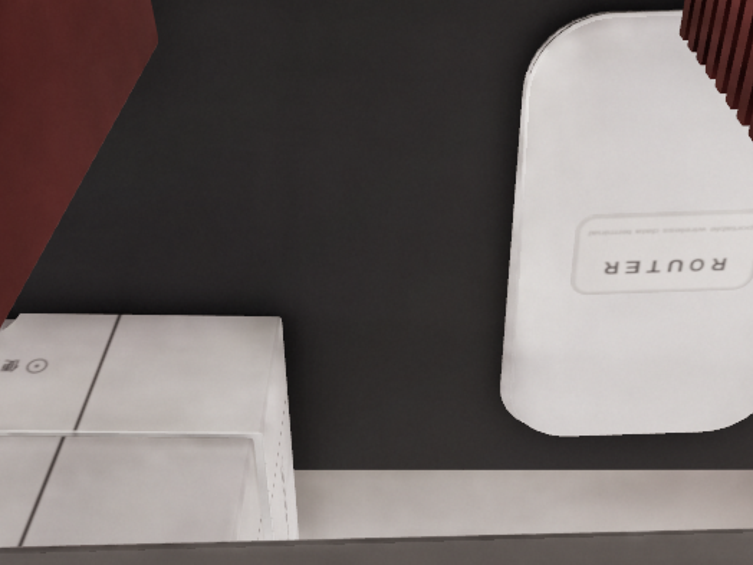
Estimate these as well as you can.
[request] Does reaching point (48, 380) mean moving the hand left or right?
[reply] Left.
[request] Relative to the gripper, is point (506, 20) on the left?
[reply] No.
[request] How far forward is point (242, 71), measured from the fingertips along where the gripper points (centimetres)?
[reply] 4 centimeters.
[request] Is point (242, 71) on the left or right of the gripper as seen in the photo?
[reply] Left.
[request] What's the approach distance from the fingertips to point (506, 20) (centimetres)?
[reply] 4 centimeters.
